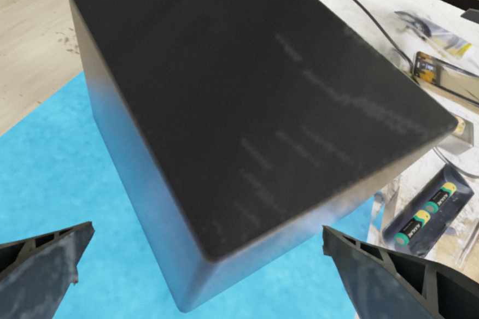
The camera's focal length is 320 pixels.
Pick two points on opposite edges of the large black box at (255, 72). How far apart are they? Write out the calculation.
Real size ~ 18.9 cm
Opposite edges: (112, 160), (342, 20)
Size in pixels = sqrt((342 - 112)**2 + (160 - 20)**2) = 269 px
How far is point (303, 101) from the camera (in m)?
0.174
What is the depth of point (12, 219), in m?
0.242
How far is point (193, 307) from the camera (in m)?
0.205
